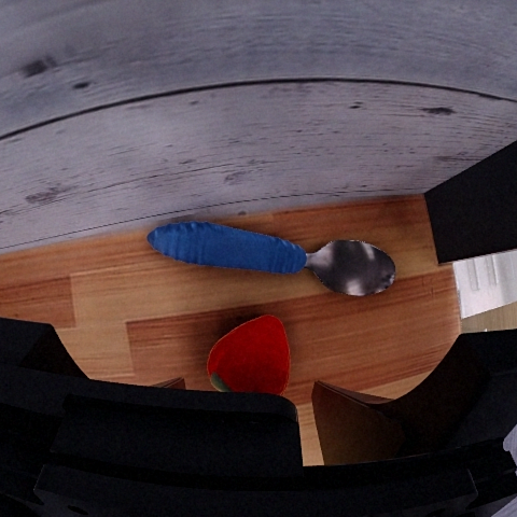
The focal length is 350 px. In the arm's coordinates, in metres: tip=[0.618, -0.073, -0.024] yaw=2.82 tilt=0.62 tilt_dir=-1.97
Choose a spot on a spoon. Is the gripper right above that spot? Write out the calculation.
Spoon: pixel (357, 266)
Spot straight below the gripper: (246, 376)
Error right in the picture ≈ 0.061 m
Error up in the picture ≈ 0.061 m
Picture right, in the arm's axes = (cos(yaw), sin(yaw)) = (cos(2.82), sin(2.82)) = (-0.949, 0.316)
Picture up, in the arm's axes = (-sin(yaw), cos(yaw)) = (-0.316, -0.949)
Move = error right × picture right + error up × picture up = 0.061 × (-0.949, 0.316) + 0.061 × (-0.316, -0.949) = (-0.077, -0.039) m
Goal = tip + move = (0.618, -0.073) + (-0.077, -0.039) = (0.541, -0.112) m
Length of the move = √((-0.077)² + (-0.039)²) = 0.086 m
Lined up (within 0.02 m)? 0.086 ≥ 0.02, so no
